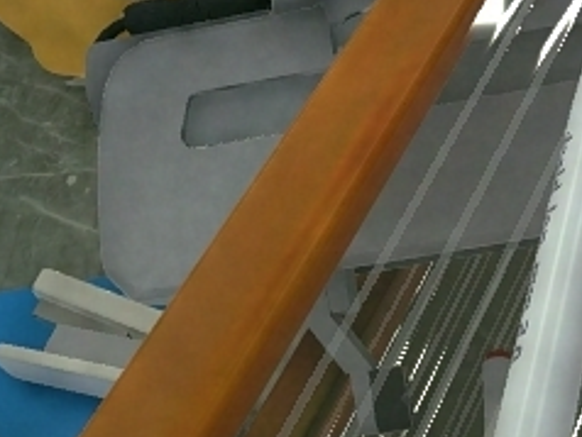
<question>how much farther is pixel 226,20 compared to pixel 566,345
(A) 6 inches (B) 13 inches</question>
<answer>A</answer>
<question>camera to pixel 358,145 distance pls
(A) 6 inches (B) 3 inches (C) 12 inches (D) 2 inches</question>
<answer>A</answer>
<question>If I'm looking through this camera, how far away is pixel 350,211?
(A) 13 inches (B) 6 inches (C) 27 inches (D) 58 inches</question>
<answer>B</answer>
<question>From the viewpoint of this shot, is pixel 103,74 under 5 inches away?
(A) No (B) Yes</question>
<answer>A</answer>
